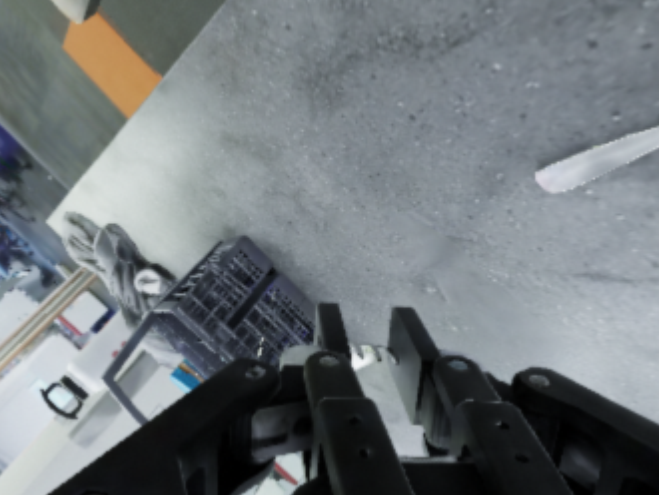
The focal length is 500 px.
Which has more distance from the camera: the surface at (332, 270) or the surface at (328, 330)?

the surface at (332, 270)

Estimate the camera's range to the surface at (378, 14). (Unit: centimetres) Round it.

27 cm

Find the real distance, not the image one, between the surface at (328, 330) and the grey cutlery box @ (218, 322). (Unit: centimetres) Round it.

42 cm

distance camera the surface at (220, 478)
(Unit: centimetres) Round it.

12 cm

